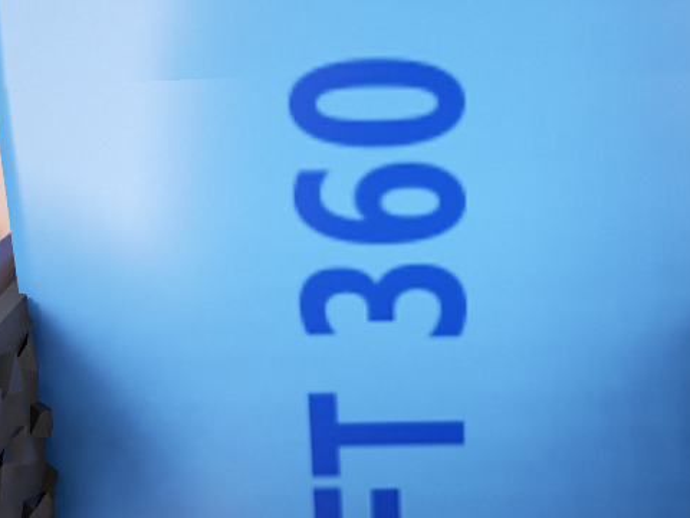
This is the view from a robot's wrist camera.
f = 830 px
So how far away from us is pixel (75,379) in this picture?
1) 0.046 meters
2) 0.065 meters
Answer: 2
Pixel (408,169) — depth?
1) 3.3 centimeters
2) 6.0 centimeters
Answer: 2
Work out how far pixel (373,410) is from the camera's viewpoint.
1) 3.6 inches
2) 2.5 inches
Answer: 2
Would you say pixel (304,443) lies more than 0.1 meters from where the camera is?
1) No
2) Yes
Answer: 1
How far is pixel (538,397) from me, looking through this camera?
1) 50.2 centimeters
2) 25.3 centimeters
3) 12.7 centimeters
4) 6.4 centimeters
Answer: 4
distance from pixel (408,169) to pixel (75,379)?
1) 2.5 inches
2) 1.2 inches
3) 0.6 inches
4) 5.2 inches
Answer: 2
